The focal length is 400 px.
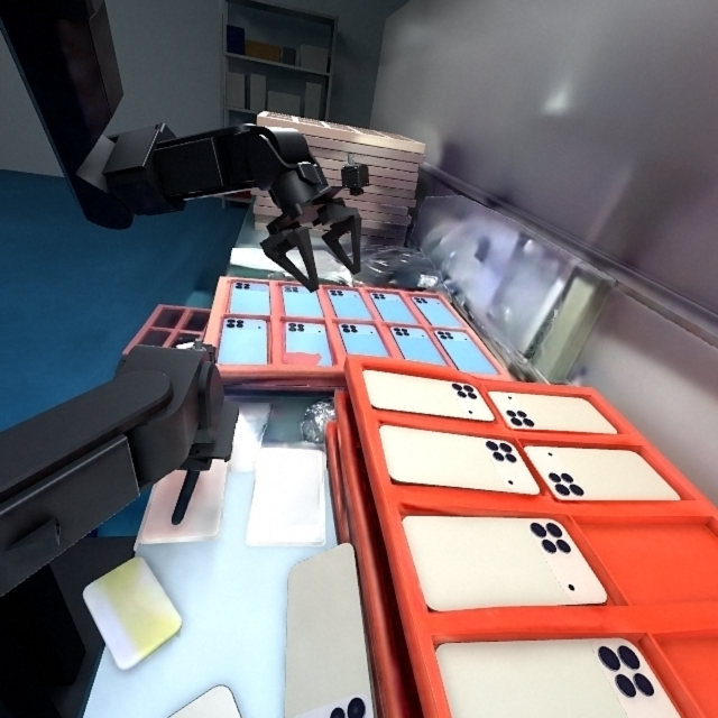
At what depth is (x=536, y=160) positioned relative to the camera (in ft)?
2.992

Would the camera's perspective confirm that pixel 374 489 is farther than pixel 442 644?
Yes

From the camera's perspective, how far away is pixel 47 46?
40.4cm

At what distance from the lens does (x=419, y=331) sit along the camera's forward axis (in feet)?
2.842

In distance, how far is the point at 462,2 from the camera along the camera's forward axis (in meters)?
1.360

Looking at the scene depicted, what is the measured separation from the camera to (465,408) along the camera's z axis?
51.0 centimetres

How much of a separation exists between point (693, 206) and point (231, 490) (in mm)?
724

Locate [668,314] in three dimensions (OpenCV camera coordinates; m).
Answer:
(0.445, -0.064, 0.582)

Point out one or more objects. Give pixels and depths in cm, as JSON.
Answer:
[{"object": "white rectangular slab", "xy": [290, 470], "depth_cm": 52.6}, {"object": "black tweezers", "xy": [175, 516], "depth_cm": 43.4}, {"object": "beige phone", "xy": [343, 674], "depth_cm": 32.2}, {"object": "white work mat", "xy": [227, 605], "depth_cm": 38.8}, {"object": "red tray", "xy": [282, 369], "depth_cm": 64.7}]

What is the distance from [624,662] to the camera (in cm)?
28.6

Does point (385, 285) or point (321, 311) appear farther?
point (385, 285)

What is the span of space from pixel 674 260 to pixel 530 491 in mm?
428

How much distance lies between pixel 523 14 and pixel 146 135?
3.215ft

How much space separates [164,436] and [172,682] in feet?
0.703

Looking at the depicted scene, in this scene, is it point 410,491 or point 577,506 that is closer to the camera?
point 410,491

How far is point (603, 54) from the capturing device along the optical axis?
2.416ft

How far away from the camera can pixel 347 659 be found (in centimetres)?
32.9

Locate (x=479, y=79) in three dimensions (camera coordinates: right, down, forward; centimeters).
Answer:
(36.0, -83.6, 120.9)
